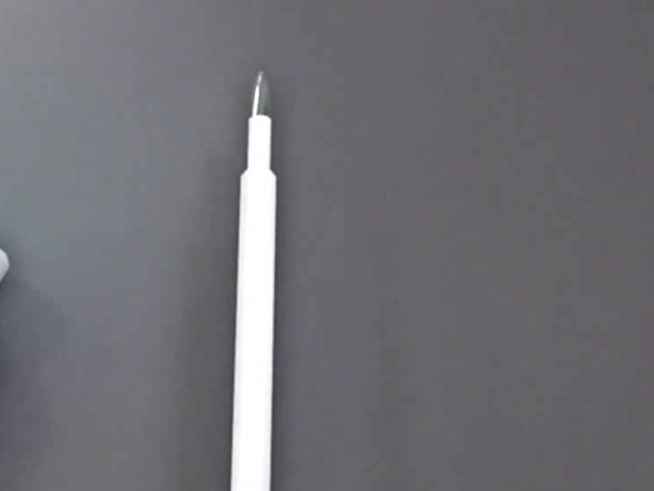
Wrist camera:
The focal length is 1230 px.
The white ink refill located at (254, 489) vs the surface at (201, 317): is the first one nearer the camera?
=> Yes
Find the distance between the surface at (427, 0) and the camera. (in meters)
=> 0.149 meters
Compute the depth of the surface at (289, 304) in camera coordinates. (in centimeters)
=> 13.8 centimeters
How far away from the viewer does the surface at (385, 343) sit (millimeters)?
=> 133 millimeters
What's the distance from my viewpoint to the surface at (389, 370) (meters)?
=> 0.132 meters
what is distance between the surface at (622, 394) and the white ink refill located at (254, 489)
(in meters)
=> 0.039 meters
